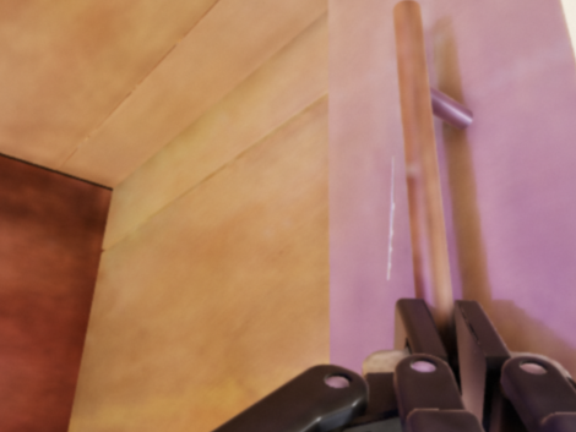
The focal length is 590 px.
- Could you estimate how much farther pixel [168, 285] is from the camera than pixel [110, 4]? (in metres)
- Something like 0.092 metres.
- How much depth separates pixel [367, 413] from pixel [213, 165]? (in metres)
- 0.502 metres farther.
- Estimate the camera's range to pixel [195, 428]. (in metres)
- It's roughly 0.499 metres from the lens.
- Pick the nearer of pixel [197, 247] and pixel [514, 56].
- That would be pixel [514, 56].
- How far is pixel [213, 165] to pixel [197, 247]? (in metres)
- It comes to 0.088 metres.
